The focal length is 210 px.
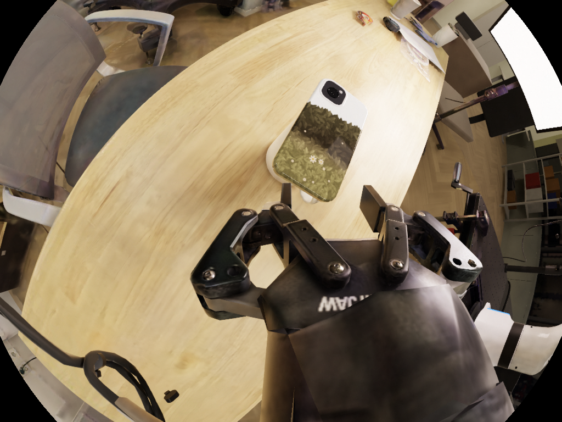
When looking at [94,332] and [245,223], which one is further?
[94,332]

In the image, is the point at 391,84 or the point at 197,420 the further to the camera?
the point at 391,84

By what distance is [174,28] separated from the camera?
3.004 feet

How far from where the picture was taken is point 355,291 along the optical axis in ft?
0.235

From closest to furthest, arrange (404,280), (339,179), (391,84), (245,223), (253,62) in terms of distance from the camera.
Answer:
(404,280)
(245,223)
(339,179)
(253,62)
(391,84)

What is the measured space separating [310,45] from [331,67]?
2.92 inches

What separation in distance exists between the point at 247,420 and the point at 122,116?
171.4 cm

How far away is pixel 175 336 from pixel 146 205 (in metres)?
0.214

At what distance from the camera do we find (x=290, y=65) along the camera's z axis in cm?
36.5

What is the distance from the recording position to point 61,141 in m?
0.694

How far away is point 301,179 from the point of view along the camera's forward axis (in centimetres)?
20.2

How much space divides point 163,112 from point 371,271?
36.6cm

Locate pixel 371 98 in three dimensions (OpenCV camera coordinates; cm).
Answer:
(21.6, -26.7, 42.4)

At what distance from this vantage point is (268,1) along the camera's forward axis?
1.048 metres

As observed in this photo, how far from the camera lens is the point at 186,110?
0.302 meters

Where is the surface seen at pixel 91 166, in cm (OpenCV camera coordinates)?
(-31.6, -7.4, 24.7)

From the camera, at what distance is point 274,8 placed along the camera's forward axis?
1.143 meters
